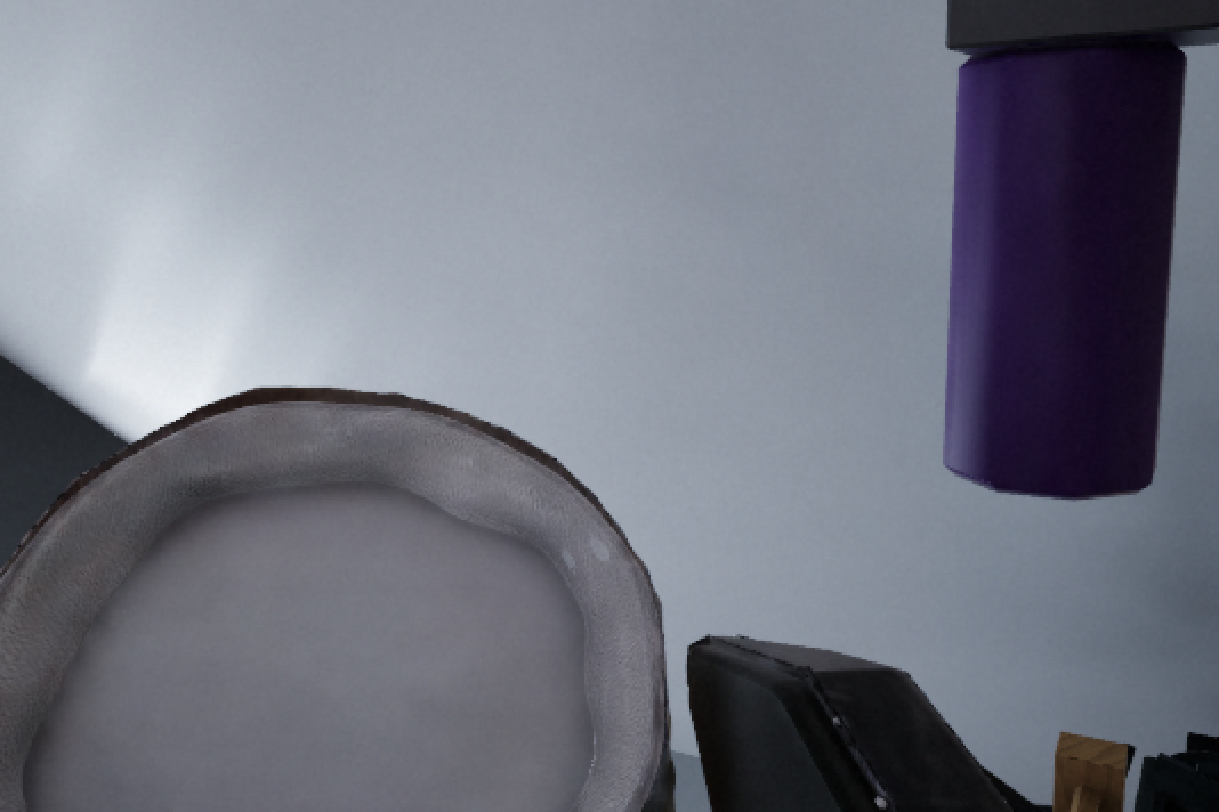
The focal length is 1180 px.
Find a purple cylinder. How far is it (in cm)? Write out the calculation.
Position in the image: (1023, 222)
Endpoints: (1055, 499), (1073, 43)
Apparent size = sqrt((1073 - 1055)**2 + (499 - 43)**2) = 456 px
Physical size ~ 3.3 cm
Distance = focal length * physical size / apparent size = 1180 * 3.3 / 456 = 8.5 cm
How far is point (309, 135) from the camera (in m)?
1.268
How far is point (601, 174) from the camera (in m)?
1.160
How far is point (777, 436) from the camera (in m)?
1.554
